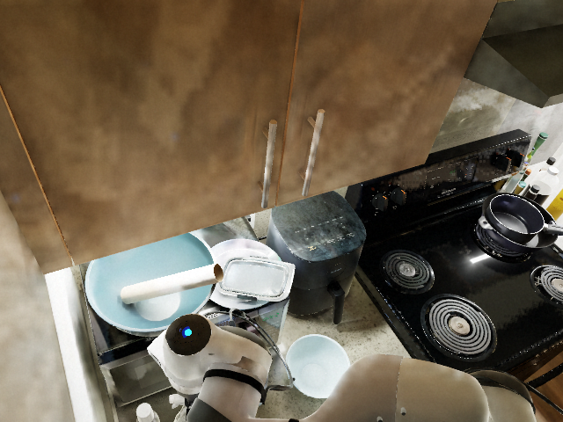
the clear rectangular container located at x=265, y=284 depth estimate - 115 centimetres.
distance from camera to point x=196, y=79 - 64 centimetres.
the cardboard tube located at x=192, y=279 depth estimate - 99 centimetres.
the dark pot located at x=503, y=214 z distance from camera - 175 centimetres.
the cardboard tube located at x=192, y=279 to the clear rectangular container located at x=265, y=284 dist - 23 centimetres.
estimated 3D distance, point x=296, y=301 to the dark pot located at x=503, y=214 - 94 centimetres.
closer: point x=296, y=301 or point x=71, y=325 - Point x=71, y=325.
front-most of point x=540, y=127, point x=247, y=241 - Point x=247, y=241.
